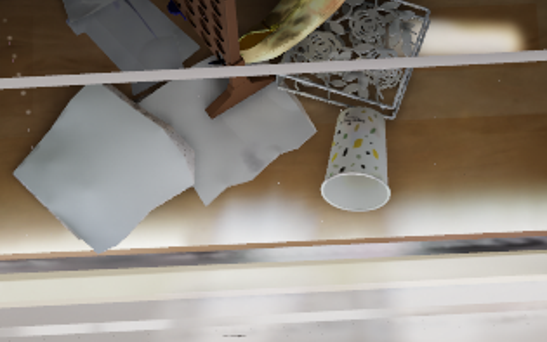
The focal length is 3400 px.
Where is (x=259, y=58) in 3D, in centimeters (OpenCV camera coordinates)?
(-1.8, -14.3, 430.4)

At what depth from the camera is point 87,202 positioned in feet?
14.019

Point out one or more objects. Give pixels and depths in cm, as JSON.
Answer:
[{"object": "patterned napkin holder", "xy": [367, 35], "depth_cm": 433.7}, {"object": "white napkin", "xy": [257, 120], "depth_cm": 432.7}]

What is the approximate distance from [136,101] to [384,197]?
0.350 metres

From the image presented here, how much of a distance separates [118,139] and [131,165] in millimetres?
38

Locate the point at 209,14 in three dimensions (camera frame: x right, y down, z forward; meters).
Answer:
(-0.080, -0.195, 4.225)

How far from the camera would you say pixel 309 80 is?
14.257ft

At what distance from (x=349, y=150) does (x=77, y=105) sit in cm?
36.0

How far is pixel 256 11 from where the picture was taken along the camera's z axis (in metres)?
4.401

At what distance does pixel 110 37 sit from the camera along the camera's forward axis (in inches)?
172.79

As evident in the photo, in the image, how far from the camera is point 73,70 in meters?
4.370

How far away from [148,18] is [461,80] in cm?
41.4

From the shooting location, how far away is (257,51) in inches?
169.23

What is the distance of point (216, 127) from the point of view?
432.2 centimetres

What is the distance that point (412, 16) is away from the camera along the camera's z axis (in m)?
4.350
